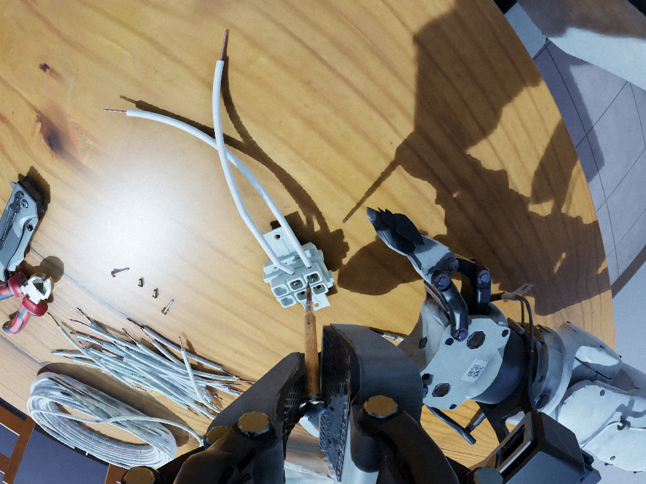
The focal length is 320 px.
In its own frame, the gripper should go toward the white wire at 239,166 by 0.04 m left and 0.07 m up.
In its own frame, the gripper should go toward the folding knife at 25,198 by 0.21 m left and 0.06 m up.
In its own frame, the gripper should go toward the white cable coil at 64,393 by 0.29 m left and 0.17 m down.
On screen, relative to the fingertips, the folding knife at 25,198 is higher.
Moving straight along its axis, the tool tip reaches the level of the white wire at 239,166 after 0.08 m.
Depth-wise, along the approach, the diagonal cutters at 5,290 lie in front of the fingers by 0.08 m.
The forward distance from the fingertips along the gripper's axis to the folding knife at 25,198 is 0.07 m.
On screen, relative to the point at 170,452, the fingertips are higher.
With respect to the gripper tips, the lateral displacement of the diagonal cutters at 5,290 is 0.30 m left.
